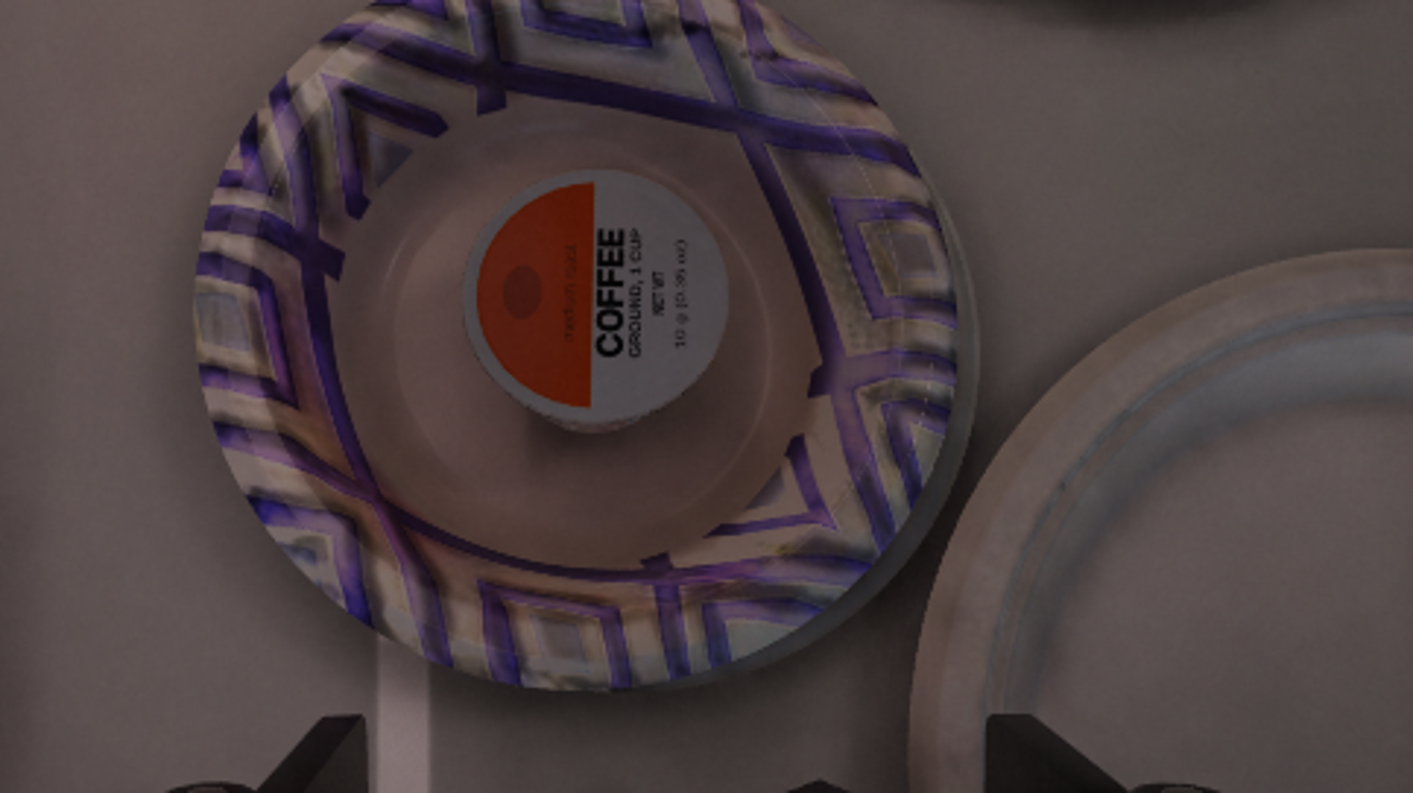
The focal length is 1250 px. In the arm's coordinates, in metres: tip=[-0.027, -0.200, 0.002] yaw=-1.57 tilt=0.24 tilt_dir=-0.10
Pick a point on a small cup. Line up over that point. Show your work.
Small cup: at (571, 329)
Where the gripper would land: (646, 741)
Gap right in the picture ≈ -0.016 m
Gap up in the picture ≈ 0.075 m
Picture right, in the arm's axes = (cos(yaw), sin(yaw)) = (cos(-1.57), sin(-1.57)) = (0.001, -1.000)
Picture up, in the arm's axes = (-sin(yaw), cos(yaw)) = (1.000, 0.001)
Move = gap right × picture right + gap up × picture up = -0.016 × (0.001, -1.000) + 0.075 × (1.000, 0.001) = (0.075, 0.016) m
Target = tip + move = (-0.027, -0.200) + (0.075, 0.016) = (0.048, -0.184) m
Distance to move = √(0.075² + 0.016²) = 0.077 m
Already lined up (within 0.02 m)? 0.077 ≥ 0.02, so no
